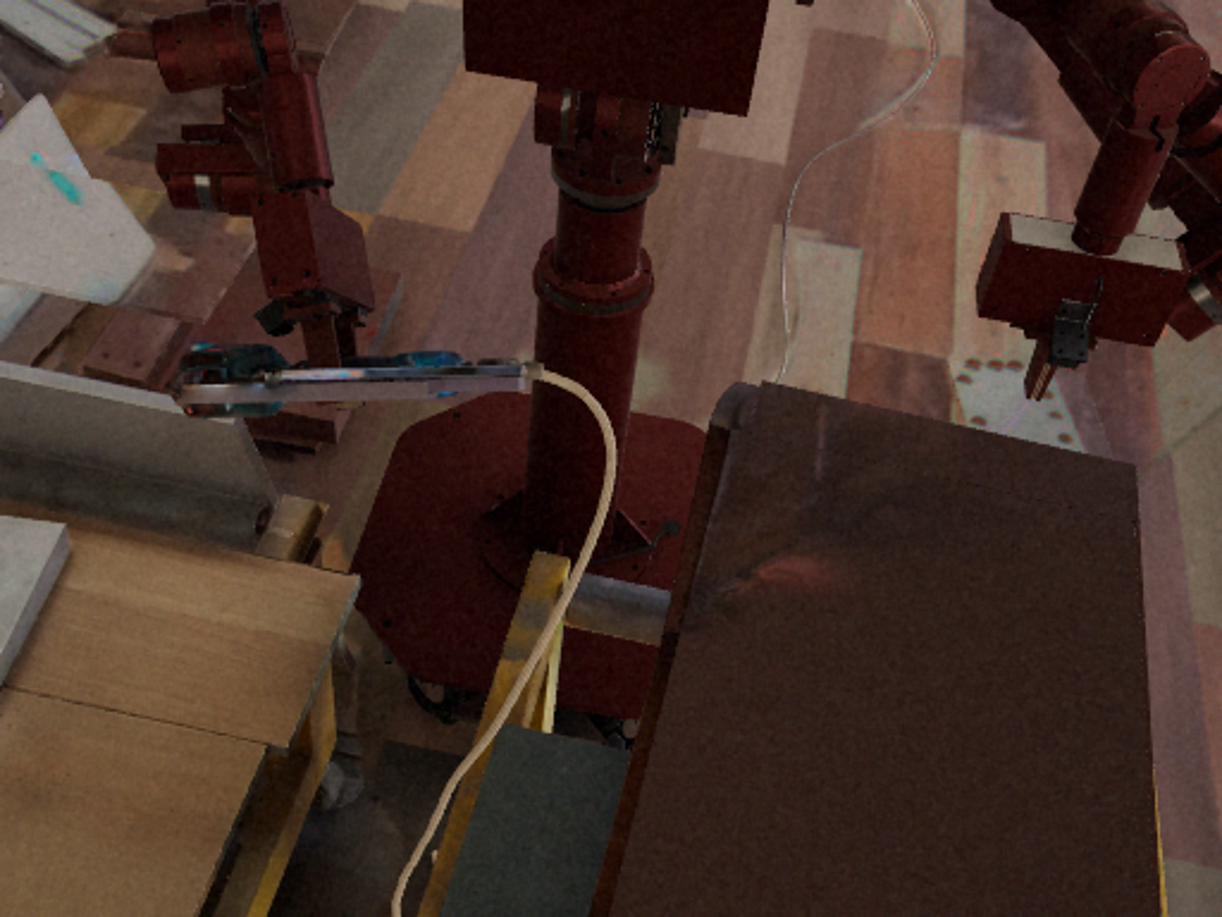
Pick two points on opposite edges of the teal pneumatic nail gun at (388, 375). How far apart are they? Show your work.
True span ≈ 27.3 cm
Opposite edges: (167, 384), (543, 369)
Apparent span = √((543 − 167)² + (384 − 369)²) = 376 px
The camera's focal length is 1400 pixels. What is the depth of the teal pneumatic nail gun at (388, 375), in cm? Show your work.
Distance = focal length × true span ÷ apparent span = 1400 × 27.3 ÷ 376 = 101.6 cm
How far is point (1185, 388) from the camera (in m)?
2.726
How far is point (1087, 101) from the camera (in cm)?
124.8
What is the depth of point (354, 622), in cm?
214.2
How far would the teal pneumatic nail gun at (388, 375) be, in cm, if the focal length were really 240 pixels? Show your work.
Distance = focal length × true span ÷ apparent span = 240 × 27.3 ÷ 376 = 17.4 cm
